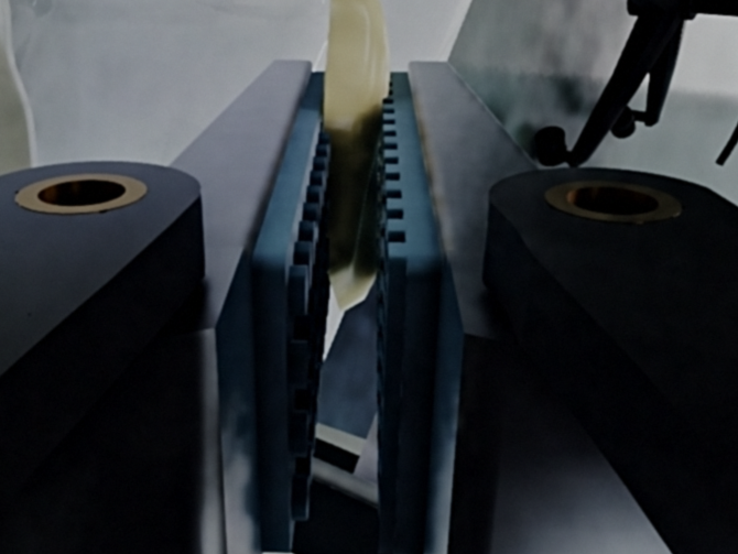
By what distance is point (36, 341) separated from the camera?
1.12 inches

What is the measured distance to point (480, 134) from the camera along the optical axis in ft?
0.250

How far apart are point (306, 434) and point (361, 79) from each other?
0.139 ft

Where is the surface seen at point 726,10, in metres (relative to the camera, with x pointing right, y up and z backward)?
(0.607, 0.452, -1.634)

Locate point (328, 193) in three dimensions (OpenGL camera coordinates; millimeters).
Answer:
(-4, 8, -88)

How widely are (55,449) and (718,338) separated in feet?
0.094

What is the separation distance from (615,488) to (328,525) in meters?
0.745

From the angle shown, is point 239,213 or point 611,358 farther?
point 239,213

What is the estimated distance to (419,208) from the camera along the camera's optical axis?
62mm

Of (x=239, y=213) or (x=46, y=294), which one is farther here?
(x=239, y=213)

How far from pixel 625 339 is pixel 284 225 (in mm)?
32

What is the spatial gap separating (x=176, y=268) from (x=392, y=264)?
17 millimetres

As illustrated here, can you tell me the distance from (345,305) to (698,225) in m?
0.067

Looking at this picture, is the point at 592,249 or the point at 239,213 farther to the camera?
the point at 239,213

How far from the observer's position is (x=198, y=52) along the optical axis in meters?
0.393

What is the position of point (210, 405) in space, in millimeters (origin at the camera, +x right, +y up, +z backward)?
(-7, -6, -41)

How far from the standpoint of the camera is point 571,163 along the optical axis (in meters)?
1.679

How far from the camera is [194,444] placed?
0.137 ft

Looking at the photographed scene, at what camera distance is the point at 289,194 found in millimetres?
64

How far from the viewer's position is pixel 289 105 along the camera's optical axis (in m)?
0.085

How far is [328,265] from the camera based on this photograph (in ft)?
0.299
